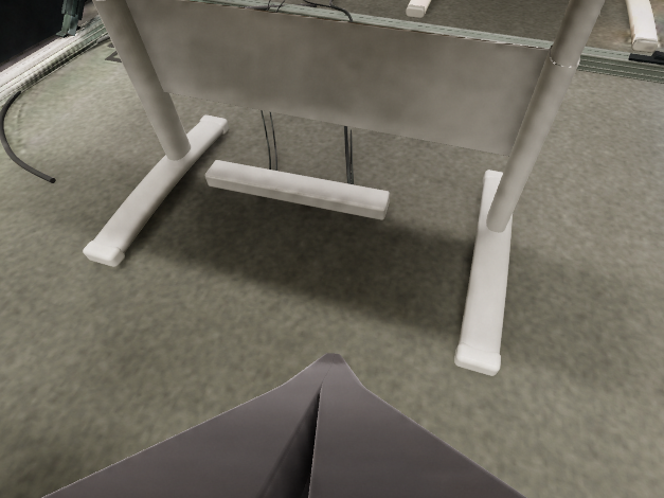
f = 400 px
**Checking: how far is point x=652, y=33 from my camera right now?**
The depth is 114.7 centimeters.

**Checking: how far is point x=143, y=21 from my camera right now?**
The depth is 68.0 centimeters.

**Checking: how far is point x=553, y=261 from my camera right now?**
The depth is 73.5 centimeters.

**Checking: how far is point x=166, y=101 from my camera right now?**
The depth is 80.7 centimeters.

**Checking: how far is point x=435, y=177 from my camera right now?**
The depth is 88.5 centimeters.

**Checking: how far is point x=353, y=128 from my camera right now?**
The depth is 100.6 centimeters.

